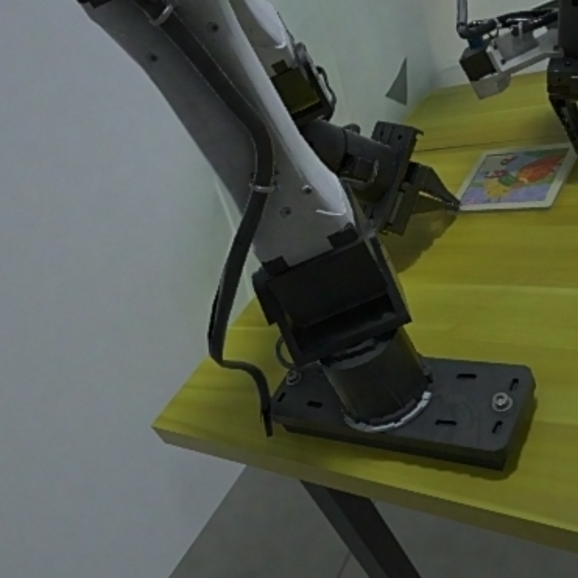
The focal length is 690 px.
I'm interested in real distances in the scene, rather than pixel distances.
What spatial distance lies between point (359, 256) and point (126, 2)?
7.58 inches

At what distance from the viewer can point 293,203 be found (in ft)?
1.277

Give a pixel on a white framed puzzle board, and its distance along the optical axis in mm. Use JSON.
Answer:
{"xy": [486, 162], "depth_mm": 717}

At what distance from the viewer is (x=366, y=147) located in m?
0.588

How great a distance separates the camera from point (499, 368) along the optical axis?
462 mm

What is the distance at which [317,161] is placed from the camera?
413 millimetres

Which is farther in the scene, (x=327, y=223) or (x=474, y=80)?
(x=474, y=80)

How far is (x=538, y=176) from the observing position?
0.648 m

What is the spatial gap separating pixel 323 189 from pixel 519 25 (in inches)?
12.31

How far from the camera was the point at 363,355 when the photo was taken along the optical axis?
0.446 meters

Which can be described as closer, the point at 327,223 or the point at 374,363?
the point at 327,223

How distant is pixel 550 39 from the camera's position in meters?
0.584

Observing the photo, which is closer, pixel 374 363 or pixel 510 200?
pixel 374 363

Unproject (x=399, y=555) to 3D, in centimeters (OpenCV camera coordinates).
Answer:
(11.7, 27.8, 73.8)

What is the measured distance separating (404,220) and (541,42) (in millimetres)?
202

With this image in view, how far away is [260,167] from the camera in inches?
13.93

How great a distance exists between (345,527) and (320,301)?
1.110 feet

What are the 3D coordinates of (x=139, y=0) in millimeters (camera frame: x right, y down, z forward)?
(-64, -123, 292)
